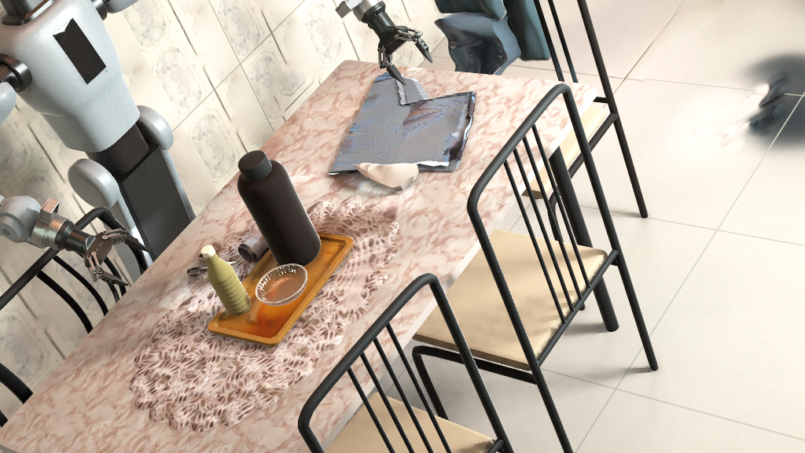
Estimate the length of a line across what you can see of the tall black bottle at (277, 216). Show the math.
True span ≈ 11.1 cm
Endpoints: (257, 227), (302, 204)
Span in the image = sqrt((302 - 257)^2 + (227 - 204)^2) = 51 px
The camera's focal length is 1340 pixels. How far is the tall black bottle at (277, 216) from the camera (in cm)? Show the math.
Depth = focal length * true span / span in the image = 1340 * 11.1 / 51 = 291.6 cm
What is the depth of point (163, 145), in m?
3.455
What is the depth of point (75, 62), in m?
3.163
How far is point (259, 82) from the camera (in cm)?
436.1
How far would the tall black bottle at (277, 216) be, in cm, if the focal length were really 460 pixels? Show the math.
Depth = focal length * true span / span in the image = 460 * 11.1 / 51 = 100.1 cm
